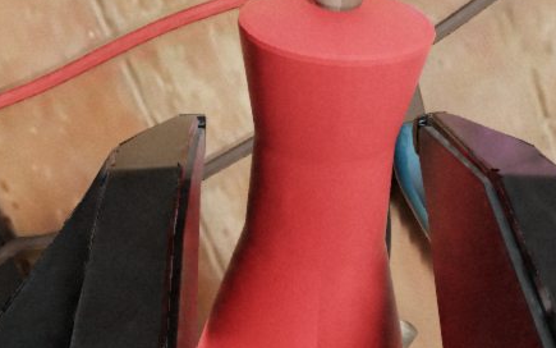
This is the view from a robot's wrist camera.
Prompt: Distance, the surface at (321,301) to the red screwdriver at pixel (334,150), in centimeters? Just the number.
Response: 1.8

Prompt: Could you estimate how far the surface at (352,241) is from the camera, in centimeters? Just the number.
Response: 9.5

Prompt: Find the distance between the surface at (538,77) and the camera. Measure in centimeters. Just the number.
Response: 22.1

